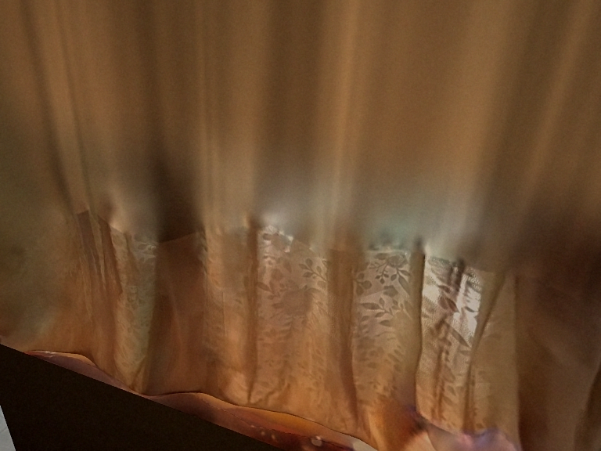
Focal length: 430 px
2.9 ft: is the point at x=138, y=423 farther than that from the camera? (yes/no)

yes

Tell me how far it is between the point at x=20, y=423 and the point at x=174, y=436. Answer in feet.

2.2 ft

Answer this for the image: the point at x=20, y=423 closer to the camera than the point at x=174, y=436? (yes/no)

no

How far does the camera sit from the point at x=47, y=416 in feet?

4.4 ft

